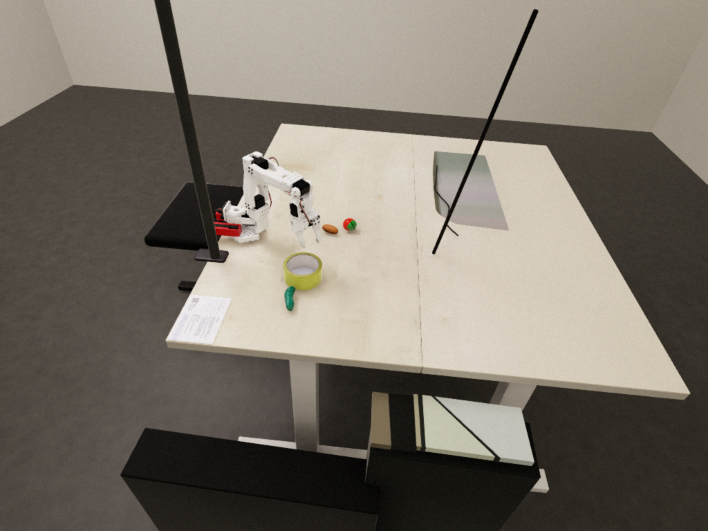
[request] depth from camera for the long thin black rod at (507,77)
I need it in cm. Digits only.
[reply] 87.0
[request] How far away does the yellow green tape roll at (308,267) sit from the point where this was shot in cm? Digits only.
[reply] 114.6
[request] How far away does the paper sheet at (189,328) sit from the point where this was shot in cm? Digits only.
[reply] 97.2
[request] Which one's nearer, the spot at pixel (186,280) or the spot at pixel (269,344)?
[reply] spot at pixel (269,344)
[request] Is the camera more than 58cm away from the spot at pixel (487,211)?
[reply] yes
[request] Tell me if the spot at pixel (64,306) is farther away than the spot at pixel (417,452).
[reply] yes
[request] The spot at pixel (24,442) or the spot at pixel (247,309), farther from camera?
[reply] spot at pixel (24,442)
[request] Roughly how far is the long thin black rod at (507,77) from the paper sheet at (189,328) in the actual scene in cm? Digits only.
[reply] 86.5
